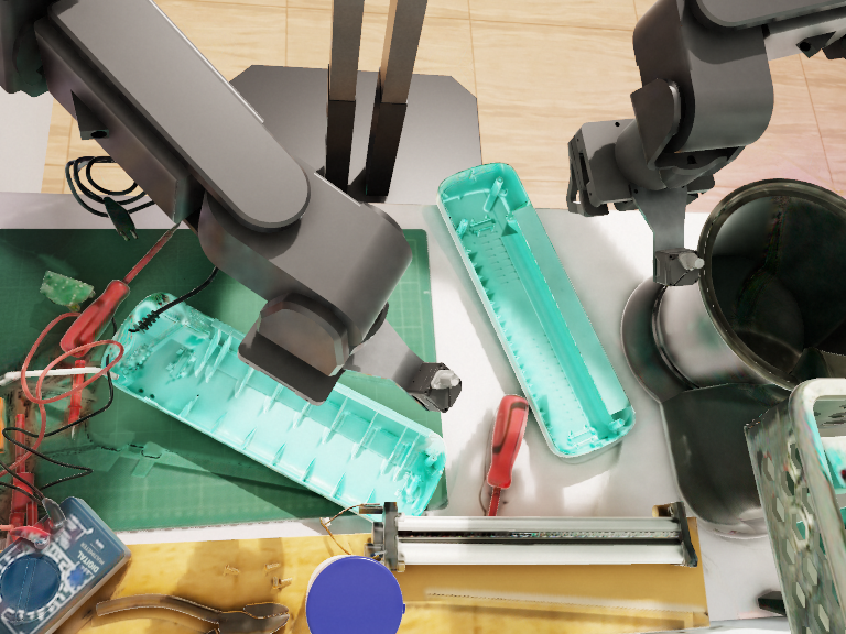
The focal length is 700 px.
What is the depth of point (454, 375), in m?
0.46
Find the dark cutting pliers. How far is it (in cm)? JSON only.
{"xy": [270, 624], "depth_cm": 56.9}
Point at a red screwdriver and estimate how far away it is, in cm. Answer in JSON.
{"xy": [505, 426], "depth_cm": 70.1}
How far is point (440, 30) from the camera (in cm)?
210.7
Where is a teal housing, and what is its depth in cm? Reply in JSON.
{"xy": [524, 251], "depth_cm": 79.7}
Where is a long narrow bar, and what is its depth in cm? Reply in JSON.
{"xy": [388, 545], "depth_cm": 58.0}
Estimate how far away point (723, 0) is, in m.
0.44
